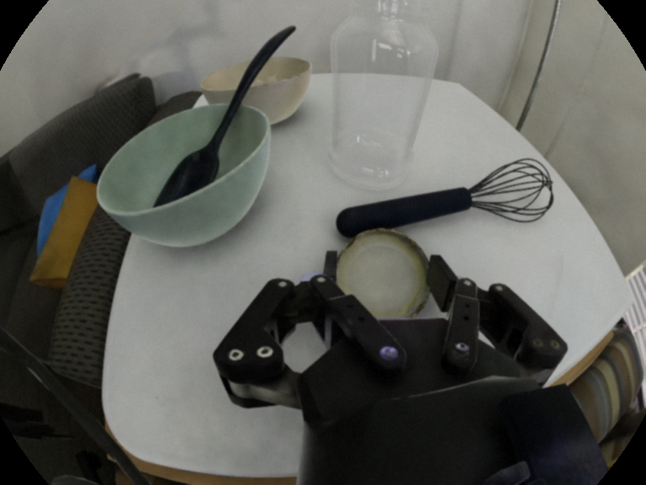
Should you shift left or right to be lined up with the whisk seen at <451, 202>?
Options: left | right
right

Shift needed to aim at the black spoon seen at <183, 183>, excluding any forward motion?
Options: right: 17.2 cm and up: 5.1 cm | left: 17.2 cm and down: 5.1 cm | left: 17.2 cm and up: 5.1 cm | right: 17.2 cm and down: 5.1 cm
left: 17.2 cm and up: 5.1 cm

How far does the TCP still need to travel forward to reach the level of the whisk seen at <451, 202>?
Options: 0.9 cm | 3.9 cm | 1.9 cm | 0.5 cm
3.9 cm

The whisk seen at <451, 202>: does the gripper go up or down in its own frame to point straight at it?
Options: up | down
up

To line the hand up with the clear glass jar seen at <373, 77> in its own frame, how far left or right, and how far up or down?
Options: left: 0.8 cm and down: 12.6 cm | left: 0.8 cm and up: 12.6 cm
left: 0.8 cm and up: 12.6 cm

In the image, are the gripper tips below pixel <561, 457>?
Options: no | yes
no

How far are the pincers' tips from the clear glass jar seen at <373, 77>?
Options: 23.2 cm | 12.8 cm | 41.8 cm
12.8 cm

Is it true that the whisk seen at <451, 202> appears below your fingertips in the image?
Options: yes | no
no

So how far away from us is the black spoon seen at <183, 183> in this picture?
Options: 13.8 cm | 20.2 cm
20.2 cm

